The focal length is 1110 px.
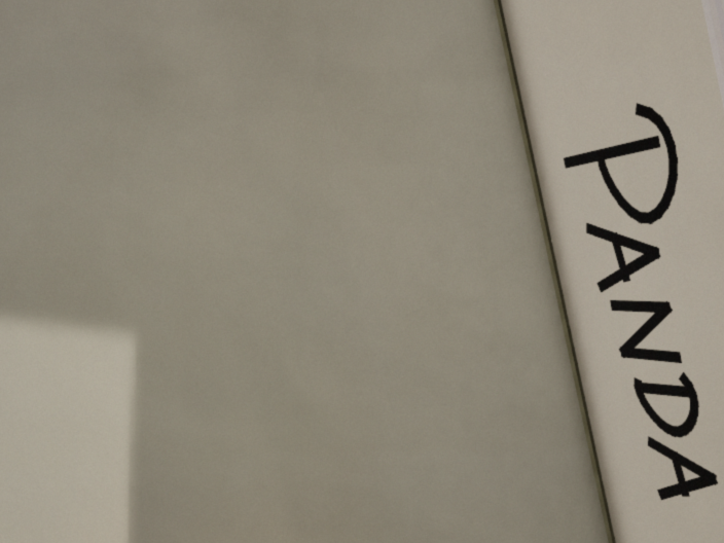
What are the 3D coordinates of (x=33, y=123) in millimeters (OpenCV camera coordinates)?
(-52, -23, 176)

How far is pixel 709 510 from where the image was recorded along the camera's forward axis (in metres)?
0.157

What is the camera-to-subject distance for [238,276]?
17.7 centimetres

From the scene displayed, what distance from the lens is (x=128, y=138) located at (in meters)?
0.176

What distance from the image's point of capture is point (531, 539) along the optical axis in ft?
0.586

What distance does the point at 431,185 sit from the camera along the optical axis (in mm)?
177

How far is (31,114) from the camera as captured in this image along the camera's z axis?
176 mm

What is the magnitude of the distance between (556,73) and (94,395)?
0.088 m

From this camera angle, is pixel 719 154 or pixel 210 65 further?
pixel 210 65

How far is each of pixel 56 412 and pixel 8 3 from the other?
0.065 m

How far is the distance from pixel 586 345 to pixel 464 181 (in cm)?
3.2

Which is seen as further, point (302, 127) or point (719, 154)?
point (302, 127)

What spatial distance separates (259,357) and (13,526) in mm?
48

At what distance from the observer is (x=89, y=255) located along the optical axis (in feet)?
0.580

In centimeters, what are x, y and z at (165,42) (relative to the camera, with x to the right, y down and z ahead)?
(-3.1, -3.6, 17.6)

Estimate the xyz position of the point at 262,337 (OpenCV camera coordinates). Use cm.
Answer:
(-1.6, 1.1, 17.7)

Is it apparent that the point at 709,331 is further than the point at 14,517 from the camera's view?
No

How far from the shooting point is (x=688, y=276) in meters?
0.151

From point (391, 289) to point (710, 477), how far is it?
5.6 cm

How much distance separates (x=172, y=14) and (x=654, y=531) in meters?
0.110

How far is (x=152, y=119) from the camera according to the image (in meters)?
0.176
